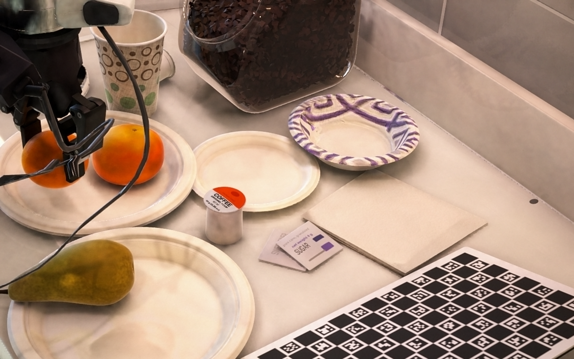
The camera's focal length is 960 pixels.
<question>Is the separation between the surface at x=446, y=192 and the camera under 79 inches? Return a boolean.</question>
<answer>True</answer>
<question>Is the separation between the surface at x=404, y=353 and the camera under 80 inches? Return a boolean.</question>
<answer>True</answer>
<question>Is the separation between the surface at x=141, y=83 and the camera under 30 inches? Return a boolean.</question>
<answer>False</answer>
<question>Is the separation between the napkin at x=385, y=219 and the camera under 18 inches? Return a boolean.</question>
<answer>False</answer>
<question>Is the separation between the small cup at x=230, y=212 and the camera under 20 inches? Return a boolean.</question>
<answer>False</answer>
